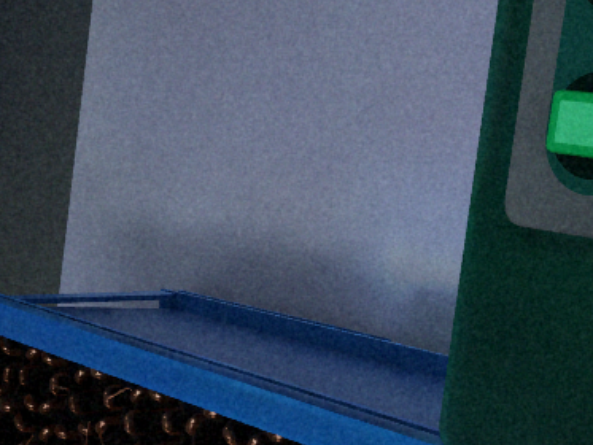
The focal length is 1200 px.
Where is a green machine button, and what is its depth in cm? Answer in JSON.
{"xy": [579, 129], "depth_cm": 25.3}
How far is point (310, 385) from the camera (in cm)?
50.3
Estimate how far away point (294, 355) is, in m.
0.580
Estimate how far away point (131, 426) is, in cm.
51.3
